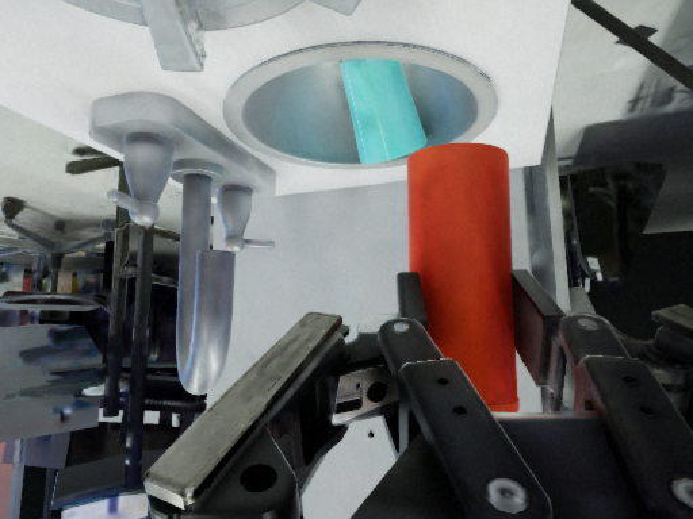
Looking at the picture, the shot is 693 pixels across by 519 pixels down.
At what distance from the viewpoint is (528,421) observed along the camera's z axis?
9.3cm

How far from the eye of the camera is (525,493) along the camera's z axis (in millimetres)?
68

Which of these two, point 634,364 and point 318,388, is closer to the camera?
point 634,364

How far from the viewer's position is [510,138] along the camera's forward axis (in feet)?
1.108

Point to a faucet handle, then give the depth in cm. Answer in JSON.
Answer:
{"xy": [146, 147], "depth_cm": 28.2}

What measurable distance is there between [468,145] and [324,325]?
3.12 inches

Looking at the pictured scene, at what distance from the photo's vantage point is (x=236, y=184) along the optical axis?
376 mm

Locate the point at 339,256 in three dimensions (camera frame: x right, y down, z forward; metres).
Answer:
(-0.007, -0.003, 0.432)

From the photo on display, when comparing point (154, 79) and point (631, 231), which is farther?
point (631, 231)

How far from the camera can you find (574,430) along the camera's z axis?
0.090 metres

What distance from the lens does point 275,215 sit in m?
0.459

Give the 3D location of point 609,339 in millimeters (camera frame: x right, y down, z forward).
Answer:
(61, 19, 113)

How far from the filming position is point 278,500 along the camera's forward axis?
7.4cm

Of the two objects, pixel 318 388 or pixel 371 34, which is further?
pixel 371 34

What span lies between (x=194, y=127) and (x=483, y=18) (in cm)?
17.3

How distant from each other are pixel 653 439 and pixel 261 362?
0.071 meters

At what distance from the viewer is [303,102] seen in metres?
0.354

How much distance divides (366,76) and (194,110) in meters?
0.108

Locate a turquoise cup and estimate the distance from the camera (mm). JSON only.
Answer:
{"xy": [386, 126], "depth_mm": 317}
